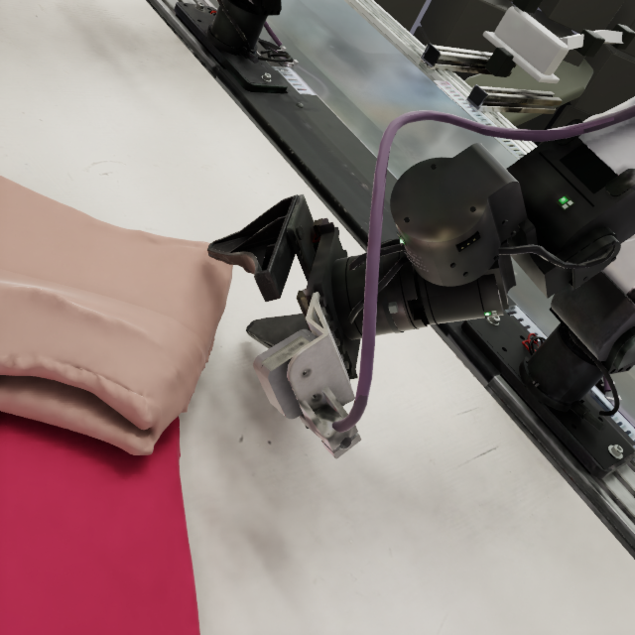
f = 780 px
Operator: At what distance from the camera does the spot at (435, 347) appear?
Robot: Approximately 0.743 metres
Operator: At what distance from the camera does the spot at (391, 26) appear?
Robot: Approximately 1.421 metres
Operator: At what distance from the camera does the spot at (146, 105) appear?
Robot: Approximately 0.838 metres
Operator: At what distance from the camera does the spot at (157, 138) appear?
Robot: Approximately 0.800 metres
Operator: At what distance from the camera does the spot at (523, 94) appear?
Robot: Approximately 1.382 metres
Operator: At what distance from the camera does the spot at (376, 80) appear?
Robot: Approximately 1.190 metres
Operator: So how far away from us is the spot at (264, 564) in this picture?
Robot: Approximately 0.492 metres
